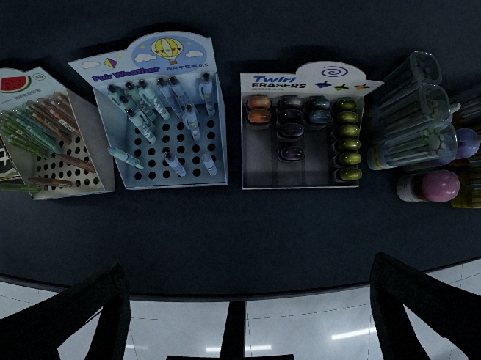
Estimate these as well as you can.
How far away does the translucent pencil at (x=48, y=108) sit from the point where this was shot? A rough figure will do.
10 inches.
Compute the x-y correction (gripper frame, no approach) needed to point the gripper at the teal pencil at (x=33, y=132). A rough figure will do.
11 inches left; 1 inch up.
Need to align with the translucent pencil at (x=48, y=108): what's my horizontal and vertical correction? A rough figure will do.
10 inches left; 2 inches up.
Should you shift left or right to be lined up with the green mechanical pencil at (x=15, y=187)?
Left.
Relative move from jaws to the mint green pen at (x=151, y=94)? A rough figure will do.
4 inches left; 1 inch up; 10 inches forward.
Left or right of the claw is point (x=462, y=74)?
Right.
Does the end effector need a leftward or rightward shift to align with point (x=412, y=26)?
Right.
How far is point (x=462, y=74) displaced vertically from the end effector's aim, in the end effector frame? A rough figure will do.
3 inches up.
